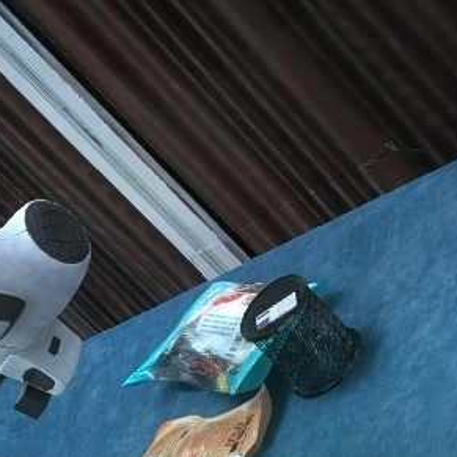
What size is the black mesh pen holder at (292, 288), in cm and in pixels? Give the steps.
Physical size ≈ 12.6 cm
Edges: (257, 293), (343, 379)
Size in pixels = √((343 − 257)² + (379 − 293)²) = 122 px
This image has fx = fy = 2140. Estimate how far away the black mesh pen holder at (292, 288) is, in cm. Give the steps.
Distance from the camera = focal length × physical size / size in pixels = 2140 × 12.6 / 122 = 221.0 cm
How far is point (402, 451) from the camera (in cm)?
198.6
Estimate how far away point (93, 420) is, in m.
2.407
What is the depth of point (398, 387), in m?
2.061
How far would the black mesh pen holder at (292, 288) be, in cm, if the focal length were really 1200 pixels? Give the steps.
Distance from the camera = focal length × physical size / size in pixels = 1200 × 12.6 / 122 = 123.9 cm
